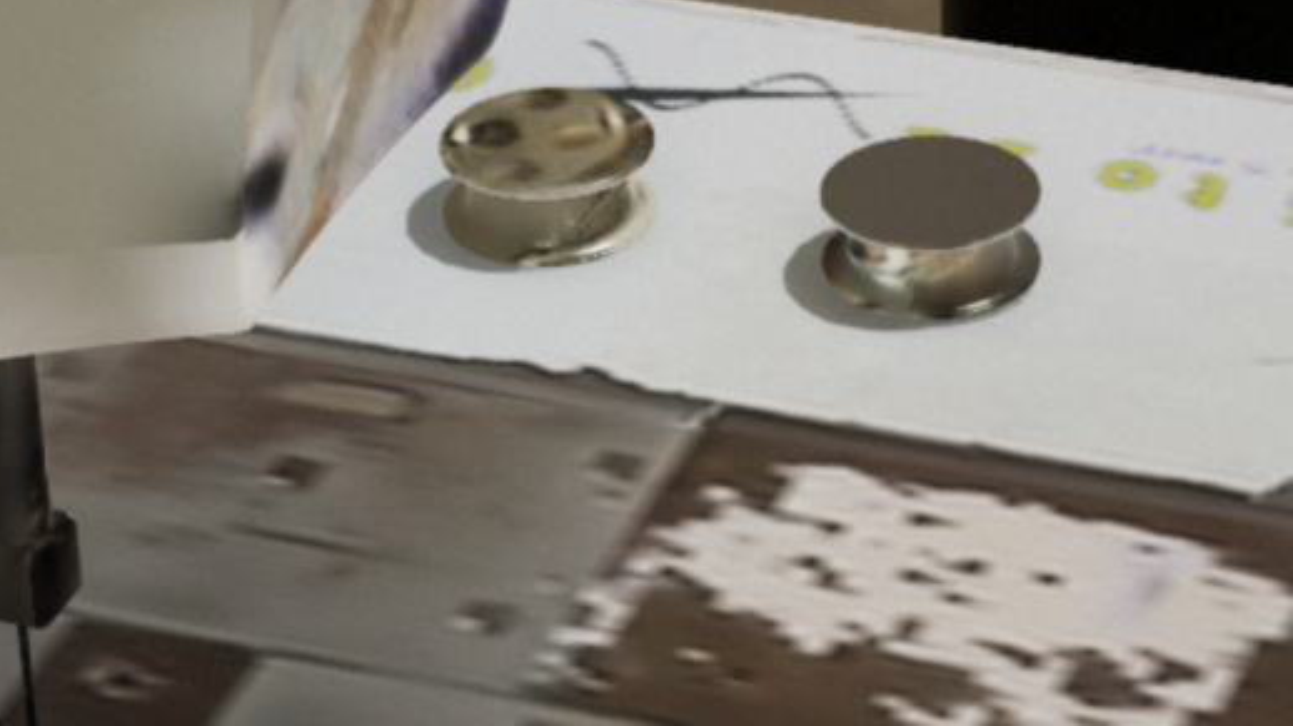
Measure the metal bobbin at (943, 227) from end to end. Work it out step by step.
Actual size ≈ 2.0 cm
Edge pixels: (838, 227), (1022, 227)
Size in the image = 1022 - 838 = 184 px
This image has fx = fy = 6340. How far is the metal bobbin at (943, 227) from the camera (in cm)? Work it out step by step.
Depth = focal length * actual size / size in the image = 6340 * 2.0 / 184 = 68.9 cm
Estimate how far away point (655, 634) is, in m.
0.64
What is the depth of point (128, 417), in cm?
68.3
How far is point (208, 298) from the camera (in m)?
0.53
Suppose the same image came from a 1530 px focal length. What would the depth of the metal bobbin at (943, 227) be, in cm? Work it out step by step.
Depth = focal length * actual size / size in the image = 1530 * 2.0 / 184 = 16.6 cm
